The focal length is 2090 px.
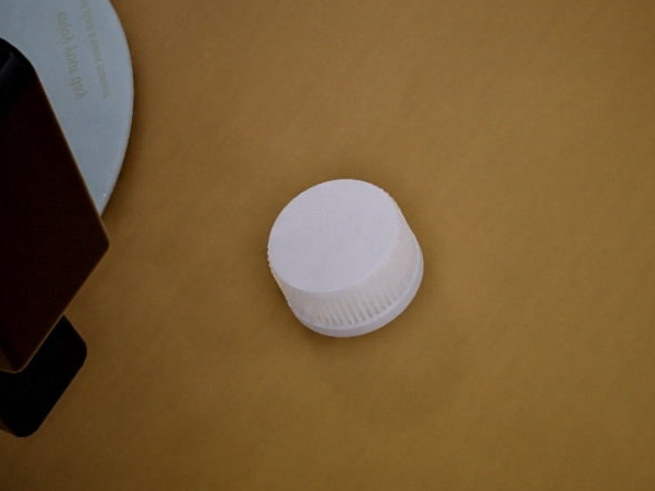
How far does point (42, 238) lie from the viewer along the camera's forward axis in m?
0.31

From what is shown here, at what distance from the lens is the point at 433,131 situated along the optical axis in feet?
1.55

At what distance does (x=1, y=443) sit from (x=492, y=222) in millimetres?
118

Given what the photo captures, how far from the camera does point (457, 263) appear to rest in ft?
1.48

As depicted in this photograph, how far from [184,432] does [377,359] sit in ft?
0.15

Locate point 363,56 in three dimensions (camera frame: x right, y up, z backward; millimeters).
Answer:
(8, 44, -492)

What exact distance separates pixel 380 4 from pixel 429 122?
0.130 feet

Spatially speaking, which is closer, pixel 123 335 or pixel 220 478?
pixel 220 478

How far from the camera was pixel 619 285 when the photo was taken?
1.429 feet

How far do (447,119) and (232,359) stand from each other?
0.07 metres

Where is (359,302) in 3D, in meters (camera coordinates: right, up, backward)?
(0.007, -0.012, -0.440)

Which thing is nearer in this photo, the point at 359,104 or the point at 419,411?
the point at 419,411

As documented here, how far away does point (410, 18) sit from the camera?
494mm

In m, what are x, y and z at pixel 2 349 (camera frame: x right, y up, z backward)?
(-0.050, -0.016, -0.320)

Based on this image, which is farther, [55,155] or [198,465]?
[198,465]

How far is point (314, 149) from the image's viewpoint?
481 mm

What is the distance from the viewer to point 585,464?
41.5 centimetres

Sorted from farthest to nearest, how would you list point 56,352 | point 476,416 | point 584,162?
1. point 584,162
2. point 476,416
3. point 56,352

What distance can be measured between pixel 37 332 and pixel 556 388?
0.451 ft

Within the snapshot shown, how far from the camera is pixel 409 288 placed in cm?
44.7

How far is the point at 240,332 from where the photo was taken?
1.504ft

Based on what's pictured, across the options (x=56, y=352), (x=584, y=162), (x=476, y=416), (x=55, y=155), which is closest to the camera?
(x=55, y=155)

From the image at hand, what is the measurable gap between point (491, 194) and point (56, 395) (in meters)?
0.12
